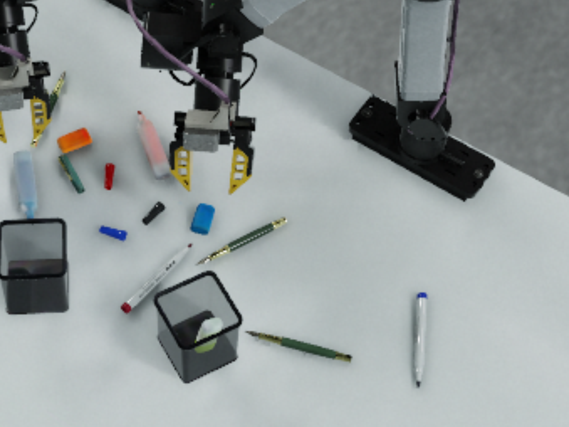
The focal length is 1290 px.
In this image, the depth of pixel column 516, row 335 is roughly 1.65 metres.
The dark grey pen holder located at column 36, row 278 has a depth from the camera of 1.53 metres.
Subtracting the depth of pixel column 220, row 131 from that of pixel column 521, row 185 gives 0.25 metres.
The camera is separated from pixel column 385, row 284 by 1.68 metres.
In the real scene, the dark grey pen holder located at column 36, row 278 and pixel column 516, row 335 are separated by 0.61 metres, point to point.
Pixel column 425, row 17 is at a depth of 1.51 metres.
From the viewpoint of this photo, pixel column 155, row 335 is 1.61 metres away.
